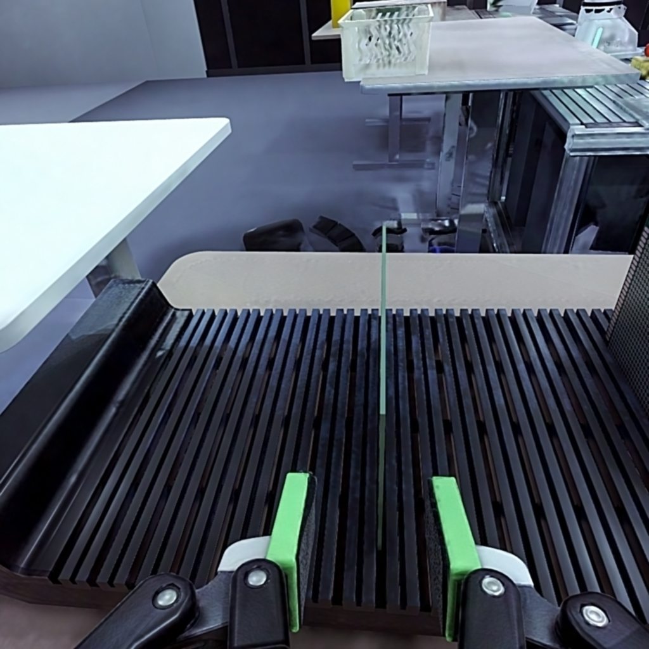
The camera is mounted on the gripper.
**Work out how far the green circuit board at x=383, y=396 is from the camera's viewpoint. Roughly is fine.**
14 cm.

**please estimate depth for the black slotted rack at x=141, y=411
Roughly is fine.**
26 cm.

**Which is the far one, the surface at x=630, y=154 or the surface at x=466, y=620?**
The surface at x=630, y=154.

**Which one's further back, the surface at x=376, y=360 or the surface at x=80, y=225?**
The surface at x=80, y=225.

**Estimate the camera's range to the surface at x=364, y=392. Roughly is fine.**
25 cm.

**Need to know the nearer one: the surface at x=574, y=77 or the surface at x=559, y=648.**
The surface at x=559, y=648.

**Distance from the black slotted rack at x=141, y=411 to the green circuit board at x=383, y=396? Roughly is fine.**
16 cm.

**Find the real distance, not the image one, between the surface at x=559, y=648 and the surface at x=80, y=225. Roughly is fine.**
53 cm.

